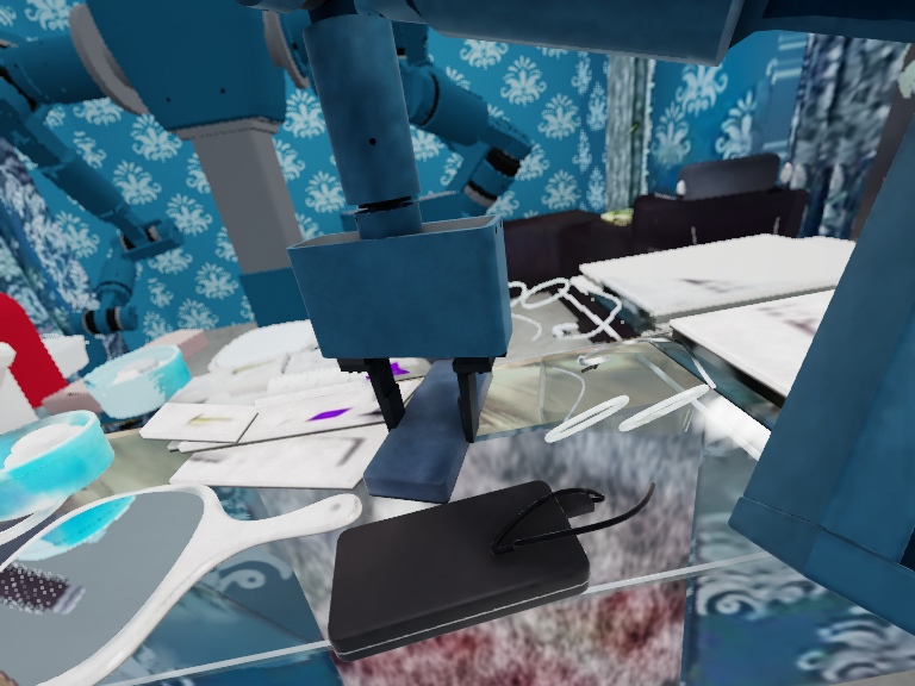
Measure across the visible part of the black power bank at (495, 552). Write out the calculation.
True span ≈ 16.9 cm
Edges: (330, 601), (641, 509)
Span in the image = √((641 - 330)² + (601 - 509)²) = 324 px
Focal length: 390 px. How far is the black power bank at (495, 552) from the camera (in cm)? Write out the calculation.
Distance = focal length × true span / span in the image = 390 × 16.9 / 324 = 20.3 cm
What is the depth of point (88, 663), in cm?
20.4
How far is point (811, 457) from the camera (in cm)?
6.1
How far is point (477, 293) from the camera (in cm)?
23.5
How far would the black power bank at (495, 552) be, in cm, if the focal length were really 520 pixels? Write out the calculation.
Distance = focal length × true span / span in the image = 520 × 16.9 / 324 = 27.1 cm
